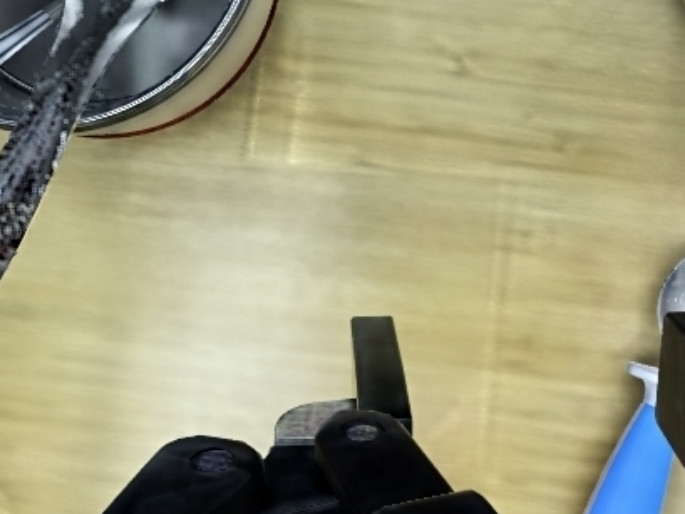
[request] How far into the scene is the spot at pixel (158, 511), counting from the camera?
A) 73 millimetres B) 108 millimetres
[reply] B
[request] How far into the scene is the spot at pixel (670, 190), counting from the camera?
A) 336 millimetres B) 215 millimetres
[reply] A
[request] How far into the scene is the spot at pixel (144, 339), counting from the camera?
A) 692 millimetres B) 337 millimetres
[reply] B
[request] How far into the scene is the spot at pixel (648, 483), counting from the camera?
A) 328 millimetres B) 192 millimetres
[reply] A
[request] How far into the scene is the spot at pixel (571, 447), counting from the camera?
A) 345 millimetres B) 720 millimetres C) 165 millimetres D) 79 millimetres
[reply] A
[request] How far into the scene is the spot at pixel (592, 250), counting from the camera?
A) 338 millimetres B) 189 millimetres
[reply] A
